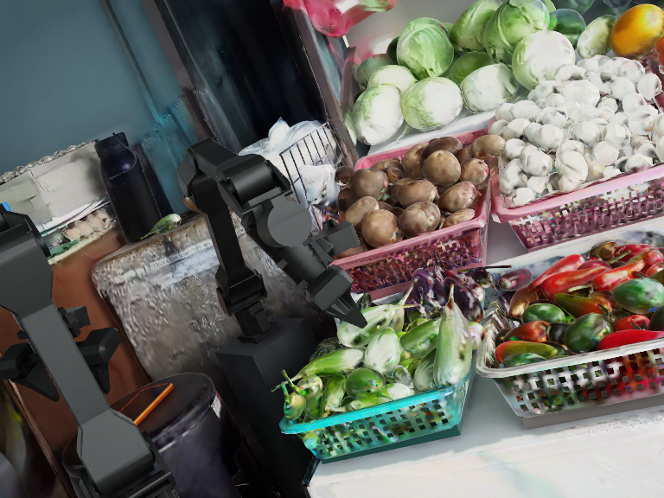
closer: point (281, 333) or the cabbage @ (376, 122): point (281, 333)
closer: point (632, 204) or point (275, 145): point (632, 204)
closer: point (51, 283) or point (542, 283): point (51, 283)
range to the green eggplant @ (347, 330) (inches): 40.7
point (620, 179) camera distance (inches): 43.6
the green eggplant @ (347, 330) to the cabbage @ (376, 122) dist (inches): 29.5
